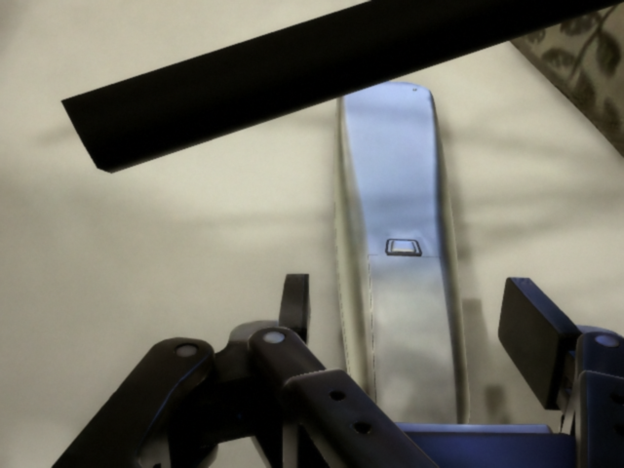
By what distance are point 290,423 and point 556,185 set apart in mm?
179

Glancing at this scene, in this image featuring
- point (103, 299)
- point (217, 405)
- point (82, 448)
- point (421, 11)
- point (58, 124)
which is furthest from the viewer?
point (58, 124)

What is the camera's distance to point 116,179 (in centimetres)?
22.8

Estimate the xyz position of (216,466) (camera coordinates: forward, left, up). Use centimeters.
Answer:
(16.6, 3.0, -7.3)

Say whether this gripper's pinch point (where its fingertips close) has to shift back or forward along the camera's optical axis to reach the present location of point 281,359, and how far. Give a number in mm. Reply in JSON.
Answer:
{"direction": "back", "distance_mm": 60}

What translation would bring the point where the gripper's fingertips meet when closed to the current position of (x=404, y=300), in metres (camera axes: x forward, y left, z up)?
(0.004, -0.001, -0.001)

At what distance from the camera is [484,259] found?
0.688ft

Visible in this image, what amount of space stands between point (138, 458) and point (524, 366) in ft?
0.347

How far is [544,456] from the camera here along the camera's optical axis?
0.287 feet

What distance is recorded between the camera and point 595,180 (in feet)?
0.749

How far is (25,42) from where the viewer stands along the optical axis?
0.277 m

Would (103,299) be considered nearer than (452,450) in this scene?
No

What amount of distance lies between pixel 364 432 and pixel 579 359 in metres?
0.056

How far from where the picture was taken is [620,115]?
0.751 feet

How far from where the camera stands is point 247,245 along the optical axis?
21.3 cm

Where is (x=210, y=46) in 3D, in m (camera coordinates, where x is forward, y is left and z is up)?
(0.282, 0.054, 0.099)

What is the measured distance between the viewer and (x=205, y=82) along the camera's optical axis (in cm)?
4.6

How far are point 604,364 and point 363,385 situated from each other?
0.230 ft

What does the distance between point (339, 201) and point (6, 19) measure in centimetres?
21.9

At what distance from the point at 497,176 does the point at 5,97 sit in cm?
23.1

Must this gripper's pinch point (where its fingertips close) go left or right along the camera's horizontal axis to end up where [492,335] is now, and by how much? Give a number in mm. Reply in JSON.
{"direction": "right", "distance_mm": 37}

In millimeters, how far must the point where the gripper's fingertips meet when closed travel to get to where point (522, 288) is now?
36

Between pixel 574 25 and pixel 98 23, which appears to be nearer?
pixel 574 25

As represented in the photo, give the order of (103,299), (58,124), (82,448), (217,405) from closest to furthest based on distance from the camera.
1. (82,448)
2. (217,405)
3. (103,299)
4. (58,124)

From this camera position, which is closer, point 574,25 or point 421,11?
point 421,11

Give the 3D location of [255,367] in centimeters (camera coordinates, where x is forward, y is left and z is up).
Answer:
(11.4, 1.2, -2.8)

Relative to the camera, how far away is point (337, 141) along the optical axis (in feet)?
0.748
